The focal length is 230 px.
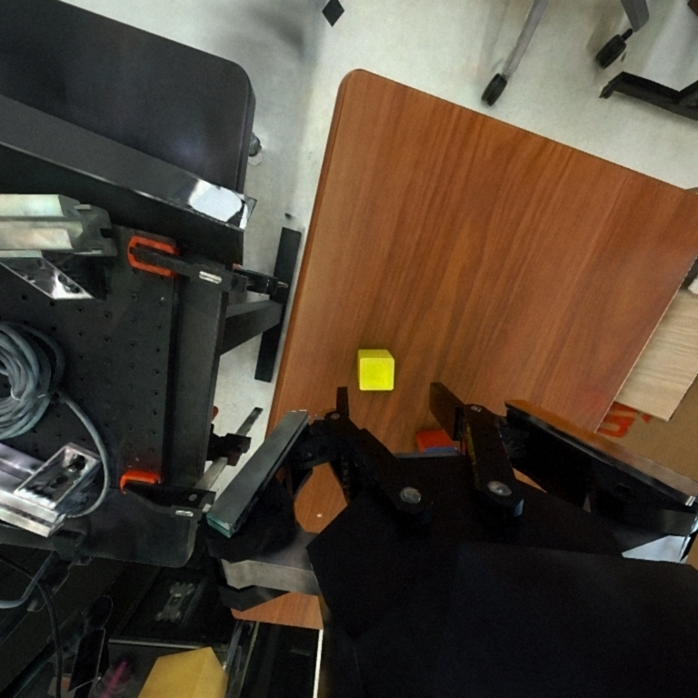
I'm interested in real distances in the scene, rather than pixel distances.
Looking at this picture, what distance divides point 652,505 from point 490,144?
9.41 inches

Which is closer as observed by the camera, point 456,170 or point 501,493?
point 501,493

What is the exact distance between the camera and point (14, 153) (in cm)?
19.8

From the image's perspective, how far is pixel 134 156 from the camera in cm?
20.7

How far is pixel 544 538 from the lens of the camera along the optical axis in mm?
59

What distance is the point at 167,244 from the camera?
0.223 m

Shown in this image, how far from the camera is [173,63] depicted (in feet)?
0.657

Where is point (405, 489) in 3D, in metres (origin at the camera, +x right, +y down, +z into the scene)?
(0.017, 0.041, 0.068)

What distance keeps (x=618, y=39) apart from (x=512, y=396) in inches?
50.85

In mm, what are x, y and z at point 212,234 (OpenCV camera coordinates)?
(-131, -110, 224)

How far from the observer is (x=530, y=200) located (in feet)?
0.639

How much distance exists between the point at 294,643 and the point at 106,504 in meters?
1.067

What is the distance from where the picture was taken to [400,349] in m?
0.222

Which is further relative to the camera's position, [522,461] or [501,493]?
[522,461]

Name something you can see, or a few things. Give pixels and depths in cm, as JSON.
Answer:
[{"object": "red arch block", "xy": [425, 439], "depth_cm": 22.9}, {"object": "grey chair", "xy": [523, 36], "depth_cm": 66.5}, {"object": "yellow block", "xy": [376, 366], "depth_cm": 19.3}, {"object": "coiled grey cable", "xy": [31, 379], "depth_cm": 22.0}]

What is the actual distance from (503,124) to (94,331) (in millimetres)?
416

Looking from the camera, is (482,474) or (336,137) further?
(336,137)

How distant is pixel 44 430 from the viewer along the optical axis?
26.4cm
